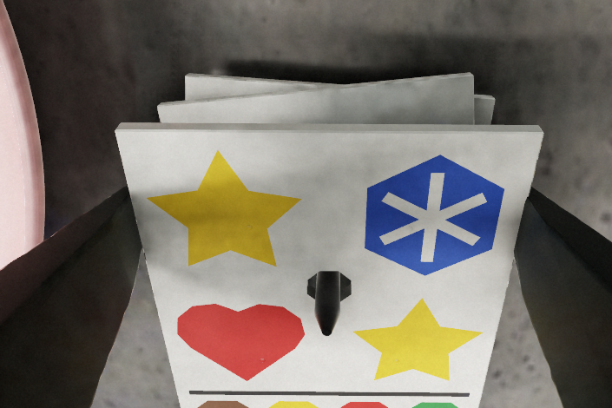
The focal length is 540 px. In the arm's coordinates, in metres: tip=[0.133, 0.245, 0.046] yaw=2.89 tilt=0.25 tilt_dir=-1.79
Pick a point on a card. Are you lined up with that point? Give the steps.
Card: at (243, 86)
Where the gripper would land: (330, 167)
Gap right in the image ~ -0.020 m
Gap up in the image ~ 0.019 m
Image right, in the arm's axes = (cos(yaw), sin(yaw)) = (cos(2.89), sin(2.89)) = (-0.969, 0.249)
Image up, in the arm's axes = (-sin(yaw), cos(yaw)) = (-0.249, -0.969)
Move = gap right * image right + gap up * image up = -0.020 * (-0.969, 0.249) + 0.019 * (-0.249, -0.969) = (0.015, -0.023) m
Target = tip + move = (0.133, 0.245) + (0.015, -0.023) = (0.148, 0.222) m
Distance to move = sqrt(0.015**2 + (-0.023)**2) = 0.027 m
Lined up (within 0.02 m)? 0.027 >= 0.02, so no
